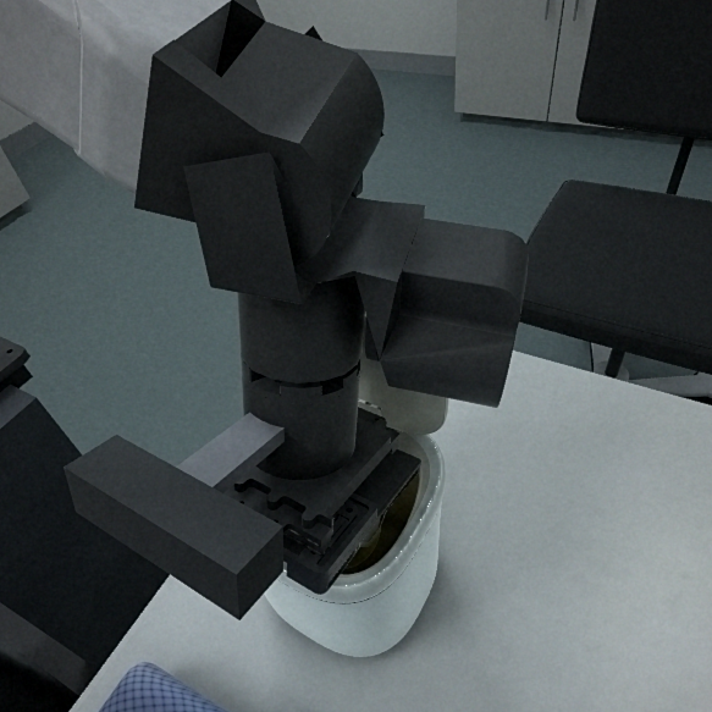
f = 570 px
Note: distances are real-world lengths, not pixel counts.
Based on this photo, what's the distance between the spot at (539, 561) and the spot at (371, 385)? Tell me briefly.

It comes to 20.8 centimeters.

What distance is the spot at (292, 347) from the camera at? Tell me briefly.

23.4 centimeters.

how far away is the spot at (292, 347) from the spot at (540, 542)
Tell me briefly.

Roughly 30.0 centimeters in a straight line.

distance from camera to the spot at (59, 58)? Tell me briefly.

Close to 16.8 centimeters.

